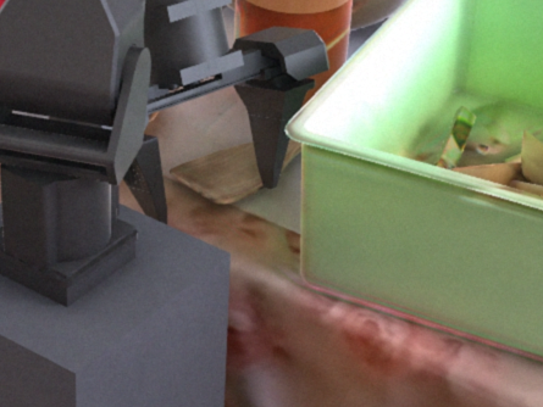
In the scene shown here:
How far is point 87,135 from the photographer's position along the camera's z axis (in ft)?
3.058

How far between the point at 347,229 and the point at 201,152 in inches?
7.82

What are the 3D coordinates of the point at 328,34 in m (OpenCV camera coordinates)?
(0.041, -0.120, 1.199)

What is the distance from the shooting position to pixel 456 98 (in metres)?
1.263

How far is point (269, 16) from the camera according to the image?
3.891ft

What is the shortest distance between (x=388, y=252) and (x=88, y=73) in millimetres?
232

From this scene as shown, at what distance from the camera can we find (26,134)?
0.903 m

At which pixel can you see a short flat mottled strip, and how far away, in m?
(450,161), 1.164 m

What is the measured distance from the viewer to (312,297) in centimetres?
105.6

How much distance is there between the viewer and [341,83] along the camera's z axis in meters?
1.048

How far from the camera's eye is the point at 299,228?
1.116 meters

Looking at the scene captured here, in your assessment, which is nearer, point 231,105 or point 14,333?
point 14,333

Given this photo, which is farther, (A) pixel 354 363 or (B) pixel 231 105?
(B) pixel 231 105

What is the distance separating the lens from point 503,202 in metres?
0.959

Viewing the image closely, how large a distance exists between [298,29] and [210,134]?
0.122 m

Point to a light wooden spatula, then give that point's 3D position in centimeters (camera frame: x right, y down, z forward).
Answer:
[227,176], at (-3.0, -1.9, 115.4)

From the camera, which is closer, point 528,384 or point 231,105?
point 528,384

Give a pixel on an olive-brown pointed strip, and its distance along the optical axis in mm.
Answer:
(539,159), 1126 mm

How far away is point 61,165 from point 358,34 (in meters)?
0.490

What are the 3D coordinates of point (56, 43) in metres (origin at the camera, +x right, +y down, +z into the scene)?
(-0.113, -0.085, 0.889)
